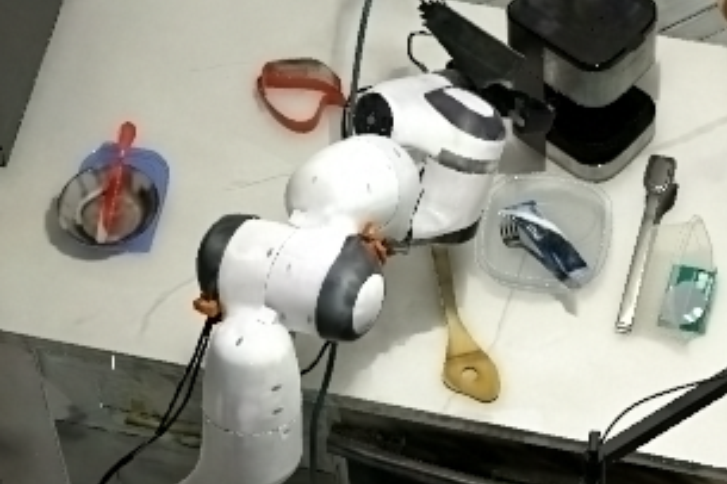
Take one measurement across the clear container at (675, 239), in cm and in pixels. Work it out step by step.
Actual size ~ 14.2 cm
Edges: (654, 331), (687, 222)
Size in the image = sqrt((687 - 654)**2 + (331 - 222)**2) = 114 px
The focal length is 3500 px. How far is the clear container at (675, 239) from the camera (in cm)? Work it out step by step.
Depth = focal length * actual size / size in the image = 3500 * 14.2 / 114 = 436.0 cm
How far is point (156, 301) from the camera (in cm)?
443.5
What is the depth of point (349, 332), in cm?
384.3
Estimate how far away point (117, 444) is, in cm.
461.6
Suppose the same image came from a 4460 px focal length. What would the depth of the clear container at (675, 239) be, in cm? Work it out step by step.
Depth = focal length * actual size / size in the image = 4460 * 14.2 / 114 = 555.5 cm
